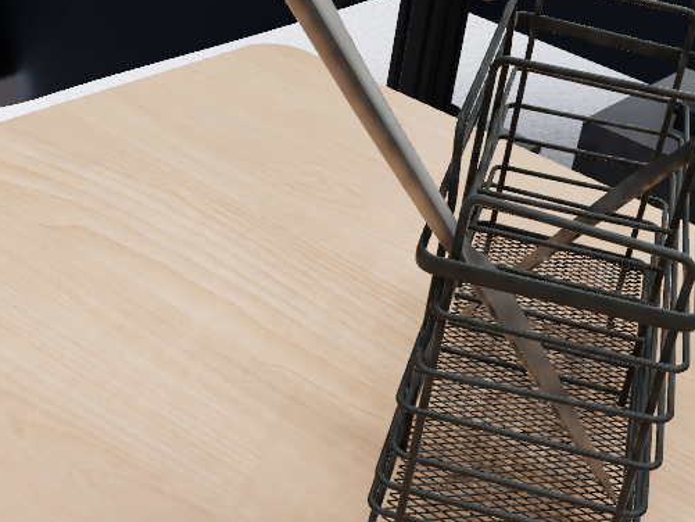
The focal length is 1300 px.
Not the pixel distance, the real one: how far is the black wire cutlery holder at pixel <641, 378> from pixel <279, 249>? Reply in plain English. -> Measured point to point, the black wire cutlery holder at pixel <641, 378> and pixel <279, 249> are 19.0 centimeters apart.
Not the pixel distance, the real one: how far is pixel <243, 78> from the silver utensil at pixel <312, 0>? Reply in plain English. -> Measured point to point, pixel <243, 78> and the silver utensil at pixel <312, 0> are 44.3 centimeters apart.
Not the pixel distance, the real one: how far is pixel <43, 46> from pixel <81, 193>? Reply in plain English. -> Measured point to point, pixel <43, 46> and pixel <81, 193> are 106.3 centimeters apart.
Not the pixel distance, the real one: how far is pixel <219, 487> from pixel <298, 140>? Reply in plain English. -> Measured point to point, pixel <219, 487> and pixel <298, 140> are 27.4 centimeters apart.
